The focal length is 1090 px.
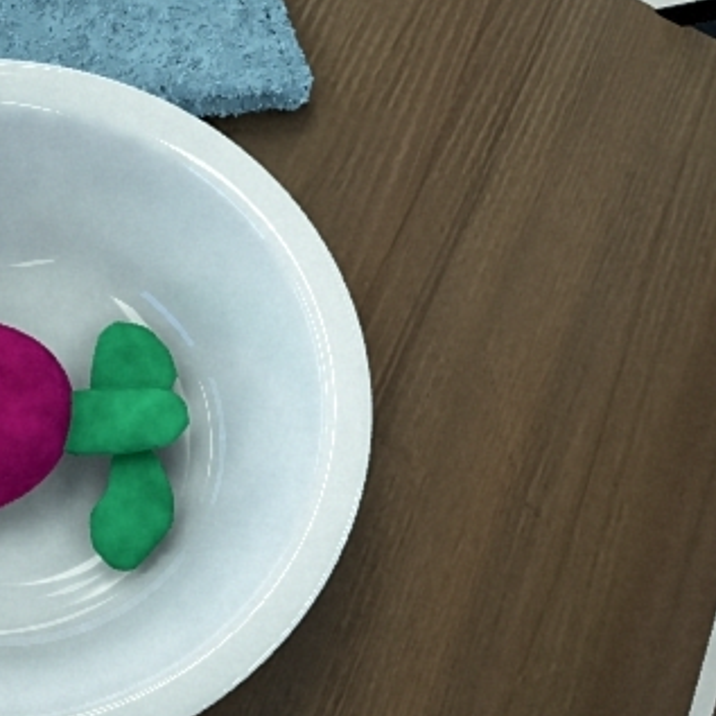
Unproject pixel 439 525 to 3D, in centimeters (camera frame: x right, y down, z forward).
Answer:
(2.9, 6.0, 38.7)

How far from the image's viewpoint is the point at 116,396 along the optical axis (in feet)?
1.12

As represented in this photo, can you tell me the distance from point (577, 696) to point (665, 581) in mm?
56

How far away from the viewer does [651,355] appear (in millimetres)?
431

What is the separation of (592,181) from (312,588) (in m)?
0.23

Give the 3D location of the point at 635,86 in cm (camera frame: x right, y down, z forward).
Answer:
(11.9, -11.6, 47.6)

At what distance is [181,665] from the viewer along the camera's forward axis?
0.937ft

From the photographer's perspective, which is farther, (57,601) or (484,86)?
(484,86)

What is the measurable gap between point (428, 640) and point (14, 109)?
21.6 centimetres

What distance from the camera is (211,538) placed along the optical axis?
1.155ft

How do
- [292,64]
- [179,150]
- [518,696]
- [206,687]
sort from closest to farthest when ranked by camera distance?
[206,687] → [179,150] → [518,696] → [292,64]

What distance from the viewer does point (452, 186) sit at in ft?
1.44

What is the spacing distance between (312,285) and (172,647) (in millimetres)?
113

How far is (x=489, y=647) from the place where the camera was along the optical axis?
0.38 metres

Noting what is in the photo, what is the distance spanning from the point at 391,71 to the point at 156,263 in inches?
5.52

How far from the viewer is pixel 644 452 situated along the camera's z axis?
416 mm

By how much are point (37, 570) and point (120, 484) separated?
0.128 feet

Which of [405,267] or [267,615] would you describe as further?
[405,267]

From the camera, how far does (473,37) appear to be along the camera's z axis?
1.527 ft

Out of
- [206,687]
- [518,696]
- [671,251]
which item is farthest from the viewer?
[671,251]

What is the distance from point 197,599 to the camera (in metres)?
0.33

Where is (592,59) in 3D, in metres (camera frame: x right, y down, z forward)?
(0.100, -0.127, 0.476)
